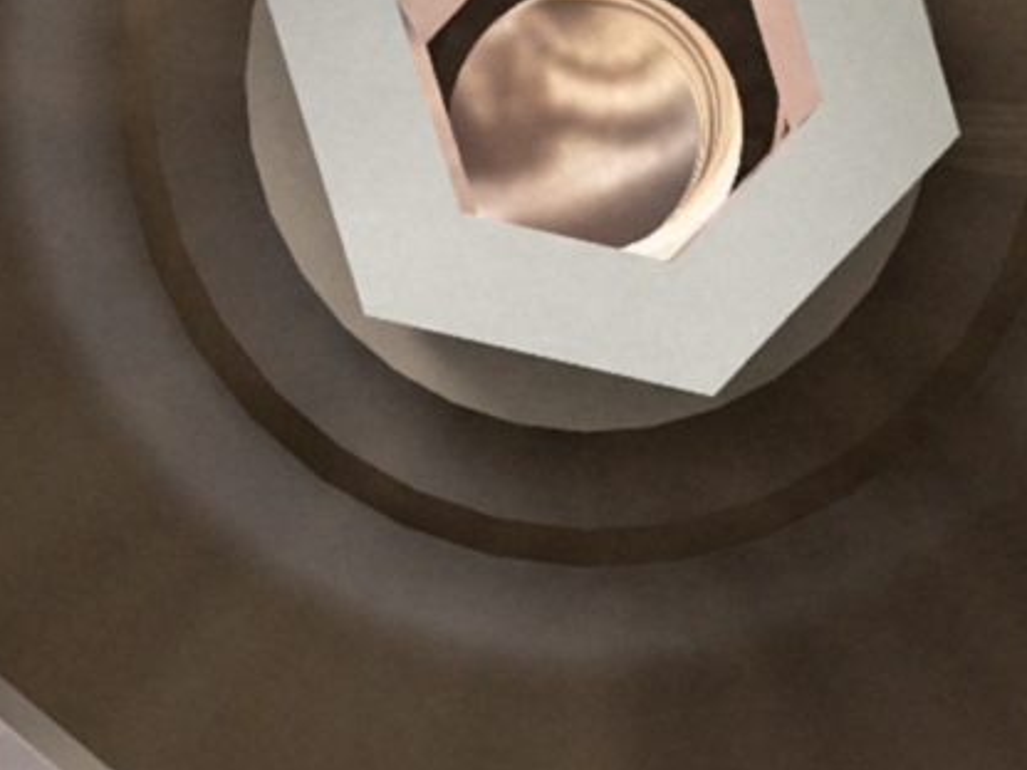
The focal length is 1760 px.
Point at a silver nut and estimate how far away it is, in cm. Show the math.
Location: (407, 226)
Opposite edges: (302, 108), (952, 108)
Size in pixels = 952 − 302 = 650 px
True size ≈ 2.3 cm
Distance = focal length × true size / size in pixels = 1760 × 2.3 / 650 = 6.2 cm
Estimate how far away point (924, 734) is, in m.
0.077
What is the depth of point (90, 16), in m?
0.077
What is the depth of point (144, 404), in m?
0.078
